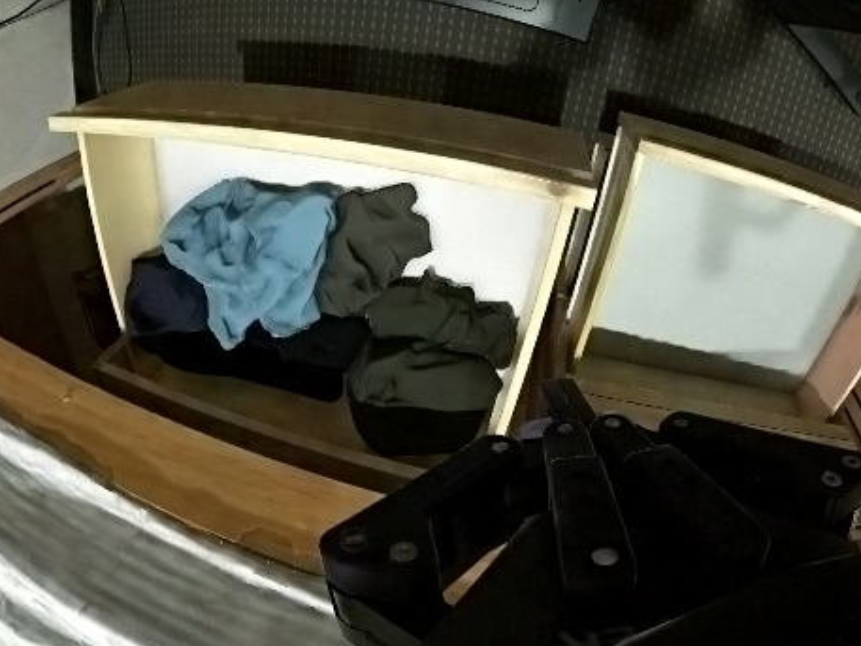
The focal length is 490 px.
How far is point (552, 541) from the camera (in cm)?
8.2
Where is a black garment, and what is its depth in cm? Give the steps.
Location: (332, 343)
Edges: (273, 341), (363, 345)
Span in pixels = sqrt((363 - 273)**2 + (345 - 341)**2) = 90 px
Actual span ~ 12.6 cm
Depth = focal length * actual span / span in pixels = 490 * 12.6 / 90 = 68.6 cm
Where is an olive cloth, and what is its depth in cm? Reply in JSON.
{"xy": [421, 362], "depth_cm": 61.7}
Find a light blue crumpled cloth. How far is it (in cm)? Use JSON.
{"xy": [264, 253], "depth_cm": 57.0}
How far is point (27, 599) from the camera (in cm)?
29.4
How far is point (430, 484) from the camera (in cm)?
10.3
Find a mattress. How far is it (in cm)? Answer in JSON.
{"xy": [91, 599], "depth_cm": 30.5}
